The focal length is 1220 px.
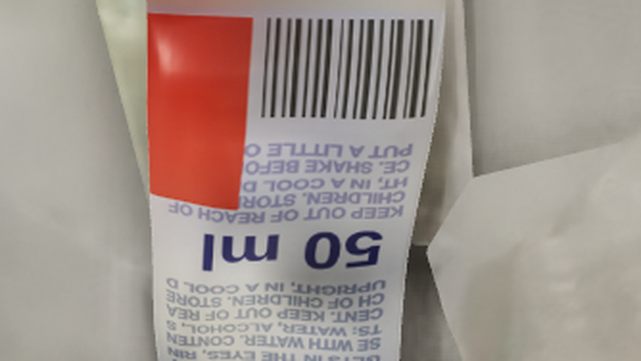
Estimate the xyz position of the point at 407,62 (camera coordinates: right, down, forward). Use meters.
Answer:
(0.010, -0.014, 0.145)

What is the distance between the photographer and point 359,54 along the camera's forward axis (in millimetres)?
145

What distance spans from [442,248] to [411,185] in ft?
0.04

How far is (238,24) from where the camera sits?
144 millimetres

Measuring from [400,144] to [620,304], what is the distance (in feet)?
0.14

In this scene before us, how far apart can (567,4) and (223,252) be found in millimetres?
52

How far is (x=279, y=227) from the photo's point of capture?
0.490 feet

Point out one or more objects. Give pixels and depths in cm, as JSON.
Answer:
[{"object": "white tube", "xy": [313, 89], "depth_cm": 14.5}]

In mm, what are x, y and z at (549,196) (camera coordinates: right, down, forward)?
(29, 2, 158)

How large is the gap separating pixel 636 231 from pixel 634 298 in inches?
0.40

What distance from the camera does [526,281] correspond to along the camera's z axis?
0.16 m

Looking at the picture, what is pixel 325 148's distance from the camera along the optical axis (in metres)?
0.15

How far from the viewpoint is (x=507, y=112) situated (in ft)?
0.52

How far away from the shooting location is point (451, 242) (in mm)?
158

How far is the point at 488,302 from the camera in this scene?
16.3 cm
